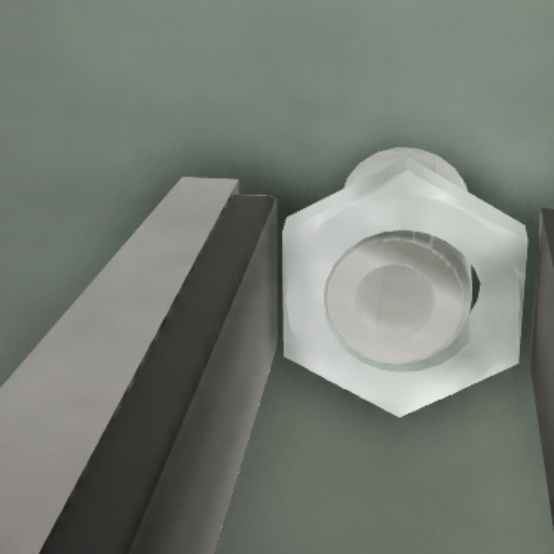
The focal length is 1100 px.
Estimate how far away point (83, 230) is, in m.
0.10
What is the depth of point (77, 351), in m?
0.06
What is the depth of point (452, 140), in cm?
9.2
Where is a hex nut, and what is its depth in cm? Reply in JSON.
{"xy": [370, 214], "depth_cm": 7.5}
